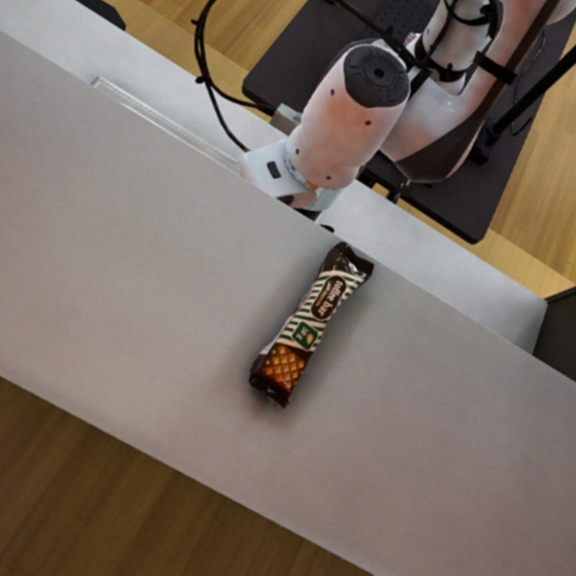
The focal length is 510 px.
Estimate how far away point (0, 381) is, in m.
1.494
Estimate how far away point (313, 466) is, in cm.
36.5
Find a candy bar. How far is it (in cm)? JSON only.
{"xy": [273, 360], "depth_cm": 35.2}
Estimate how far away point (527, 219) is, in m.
2.304
